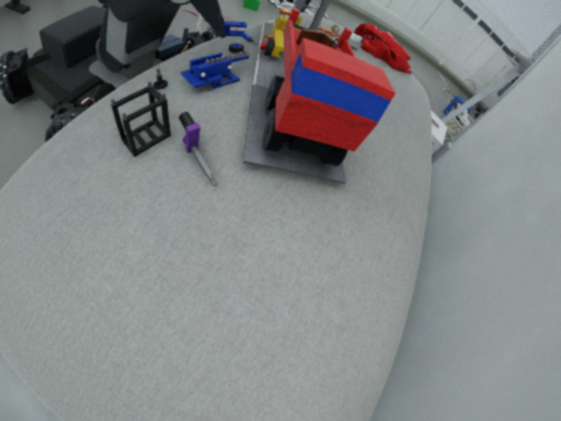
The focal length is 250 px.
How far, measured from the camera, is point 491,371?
208 mm

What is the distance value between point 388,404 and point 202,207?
0.44 meters

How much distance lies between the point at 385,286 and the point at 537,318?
0.787 ft

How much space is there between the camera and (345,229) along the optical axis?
0.874ft

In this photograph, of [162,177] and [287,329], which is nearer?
[287,329]

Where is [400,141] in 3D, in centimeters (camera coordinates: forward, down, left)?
(39.6, -11.9, -20.8)

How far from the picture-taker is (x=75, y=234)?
17.5 centimetres

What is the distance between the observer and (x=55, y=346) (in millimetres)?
131

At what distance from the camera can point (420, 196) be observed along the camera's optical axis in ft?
1.24

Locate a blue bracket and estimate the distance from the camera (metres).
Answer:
(241, 24), 0.284 metres

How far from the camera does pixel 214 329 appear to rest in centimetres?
18.3

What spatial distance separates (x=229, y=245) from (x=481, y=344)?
1.260 feet

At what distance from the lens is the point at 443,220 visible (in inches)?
22.93

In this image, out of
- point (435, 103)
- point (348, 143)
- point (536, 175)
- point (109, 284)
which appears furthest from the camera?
point (435, 103)

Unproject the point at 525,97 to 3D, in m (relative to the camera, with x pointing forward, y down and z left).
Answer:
(0.433, -0.327, -0.706)

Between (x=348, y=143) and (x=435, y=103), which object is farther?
(x=435, y=103)

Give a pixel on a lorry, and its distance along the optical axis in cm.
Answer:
(342, 101), 18.3 cm

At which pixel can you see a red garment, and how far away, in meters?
(385,44), 0.523 meters

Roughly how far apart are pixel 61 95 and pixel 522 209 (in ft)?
3.69

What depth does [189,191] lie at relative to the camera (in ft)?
0.74
